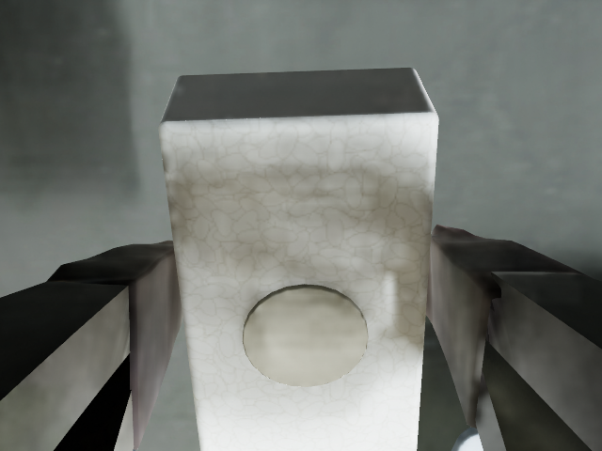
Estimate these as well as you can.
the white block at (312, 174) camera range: 3.9 inches.
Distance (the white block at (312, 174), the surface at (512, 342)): 1.3 inches.
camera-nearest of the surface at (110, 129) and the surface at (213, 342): The surface at (213, 342).
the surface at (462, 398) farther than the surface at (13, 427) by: 1.8 inches.
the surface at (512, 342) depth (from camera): 3.5 inches.
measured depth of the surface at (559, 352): 2.9 inches.
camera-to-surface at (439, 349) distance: 10.1 inches.
